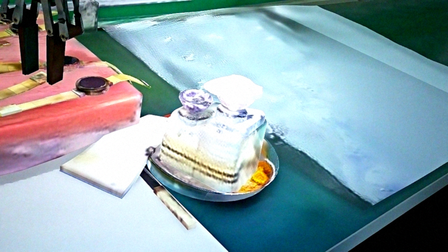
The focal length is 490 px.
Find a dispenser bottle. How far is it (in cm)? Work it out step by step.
Location: (199, 145)
Edges: (164, 129), (261, 151)
Apparent size = sqrt((261 - 164)**2 + (151 - 129)**2) = 99 px
Physical size ~ 11.6 cm
Depth = focal length * physical size / apparent size = 490 * 11.6 / 99 = 57.4 cm
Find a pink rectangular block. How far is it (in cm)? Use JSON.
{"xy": [34, 113], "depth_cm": 52.4}
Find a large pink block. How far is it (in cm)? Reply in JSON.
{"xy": [89, 124], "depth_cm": 56.0}
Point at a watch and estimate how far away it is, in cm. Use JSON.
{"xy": [12, 90], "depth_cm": 55.2}
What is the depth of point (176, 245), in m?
0.482
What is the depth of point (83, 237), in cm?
47.1
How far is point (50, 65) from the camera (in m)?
0.562
